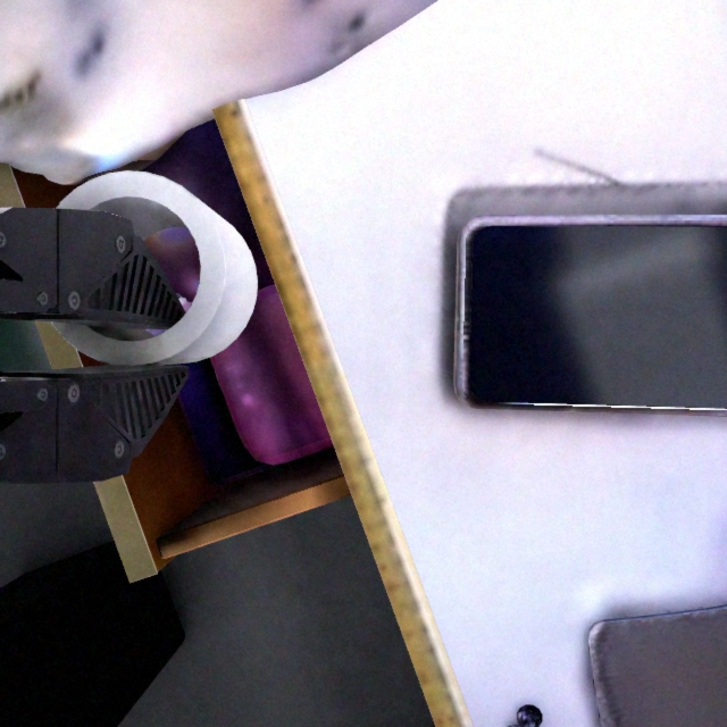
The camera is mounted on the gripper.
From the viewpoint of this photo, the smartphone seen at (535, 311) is 217mm away.
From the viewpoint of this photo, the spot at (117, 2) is 217mm away.
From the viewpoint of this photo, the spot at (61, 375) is 141mm away.
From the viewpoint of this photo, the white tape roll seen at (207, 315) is 185mm away.
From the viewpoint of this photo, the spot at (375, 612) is 679mm away.
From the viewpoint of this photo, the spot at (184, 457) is 374mm away.
